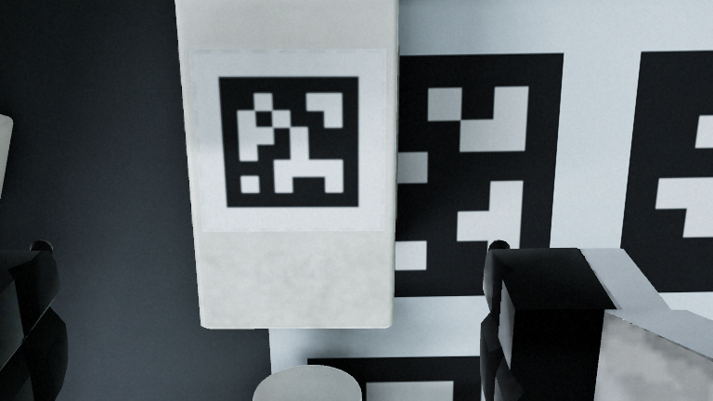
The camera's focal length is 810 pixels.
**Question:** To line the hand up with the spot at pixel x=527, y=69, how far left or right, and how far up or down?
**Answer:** Right 0.040 metres, up 0.017 metres

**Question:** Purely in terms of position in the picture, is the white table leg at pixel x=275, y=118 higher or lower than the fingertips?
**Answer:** Higher

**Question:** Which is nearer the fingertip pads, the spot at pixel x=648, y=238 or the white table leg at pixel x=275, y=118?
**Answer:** The white table leg at pixel x=275, y=118

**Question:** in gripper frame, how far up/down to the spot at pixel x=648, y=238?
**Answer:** Down 0.015 metres

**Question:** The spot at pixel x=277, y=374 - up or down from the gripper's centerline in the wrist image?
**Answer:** Down

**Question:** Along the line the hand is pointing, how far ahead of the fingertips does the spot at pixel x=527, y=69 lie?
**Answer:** 0.056 metres

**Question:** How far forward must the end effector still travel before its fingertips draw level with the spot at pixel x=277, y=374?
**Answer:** 0.048 metres

